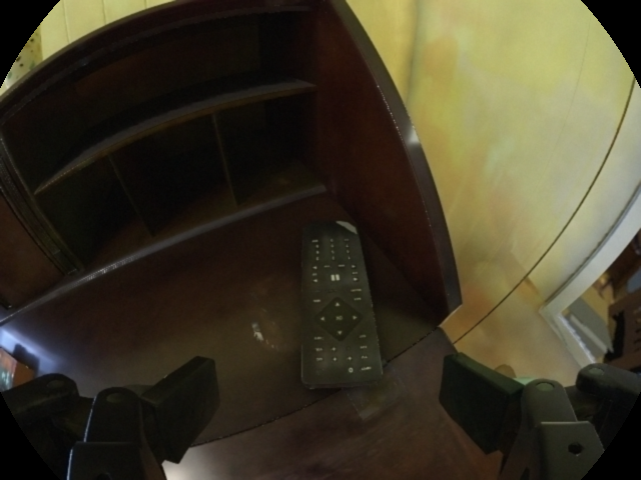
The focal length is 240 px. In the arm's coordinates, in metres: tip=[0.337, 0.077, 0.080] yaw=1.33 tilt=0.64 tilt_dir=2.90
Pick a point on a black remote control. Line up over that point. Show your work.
Black remote control: at (325, 351)
Going straight down, the gripper lands at: (326, 396)
Offset right in the picture ~ -0.002 m
Offset up in the picture ~ 0.029 m
Picture right, in the arm's axes = (cos(yaw), sin(yaw)) = (cos(1.33), sin(1.33)) = (0.238, 0.971)
Picture up, in the arm's axes = (-sin(yaw), cos(yaw)) = (-0.971, 0.238)
Move = offset right * picture right + offset up * picture up = -0.002 * (0.238, 0.971) + 0.029 * (-0.971, 0.238) = (-0.029, 0.005) m
New position = tip + move = (0.337, 0.077) + (-0.029, 0.005) = (0.308, 0.082) m
Length of the move = sqrt((-0.029)**2 + 0.005**2) = 0.029 m
Lined up already (within 0.02 m)? 0.029 >= 0.02, so no
